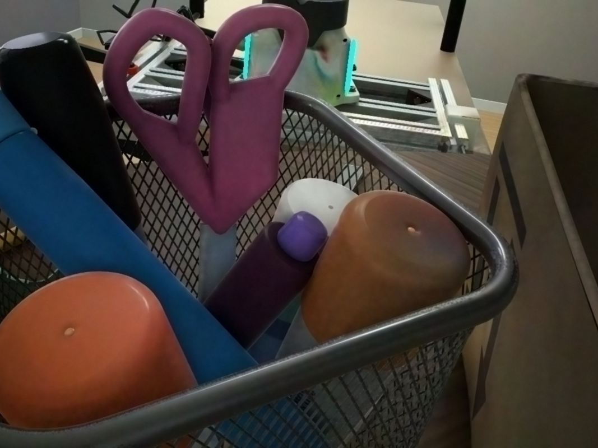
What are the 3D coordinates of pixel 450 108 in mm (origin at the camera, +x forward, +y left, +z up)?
(896, -220, 168)

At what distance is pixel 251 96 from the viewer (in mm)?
150

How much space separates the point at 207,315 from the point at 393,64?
47.17 inches

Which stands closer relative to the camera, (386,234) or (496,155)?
(386,234)

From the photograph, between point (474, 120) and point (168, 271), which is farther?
point (474, 120)

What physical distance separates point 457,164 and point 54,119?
31.0 centimetres

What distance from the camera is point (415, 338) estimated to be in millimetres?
92

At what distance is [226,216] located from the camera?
0.160 metres

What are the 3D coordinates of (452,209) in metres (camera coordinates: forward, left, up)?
(0.123, -0.031, 0.003)

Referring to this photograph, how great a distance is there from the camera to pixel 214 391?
0.078 m

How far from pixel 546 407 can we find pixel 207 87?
103 mm

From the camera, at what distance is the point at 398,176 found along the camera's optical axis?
13.6 centimetres

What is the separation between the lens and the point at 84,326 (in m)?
0.090

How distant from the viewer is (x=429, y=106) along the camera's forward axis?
0.941m

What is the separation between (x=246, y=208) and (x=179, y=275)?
12.0 cm

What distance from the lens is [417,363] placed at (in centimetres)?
10.6

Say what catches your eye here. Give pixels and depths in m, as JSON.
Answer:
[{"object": "pink scissors", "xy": [232, 126], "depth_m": 0.151}, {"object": "pen holder", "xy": [138, 424], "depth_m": 0.073}]

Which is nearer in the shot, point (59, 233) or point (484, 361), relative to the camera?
point (59, 233)
